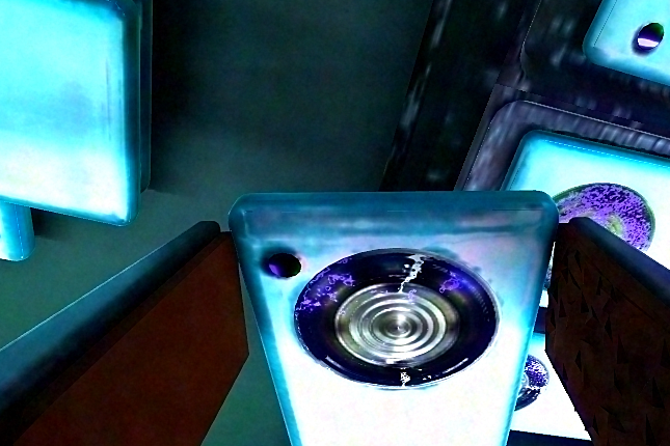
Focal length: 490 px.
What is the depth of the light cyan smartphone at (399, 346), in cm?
9.8
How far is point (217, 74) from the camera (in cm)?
12.0
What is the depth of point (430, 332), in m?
0.095
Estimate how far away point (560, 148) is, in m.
0.120
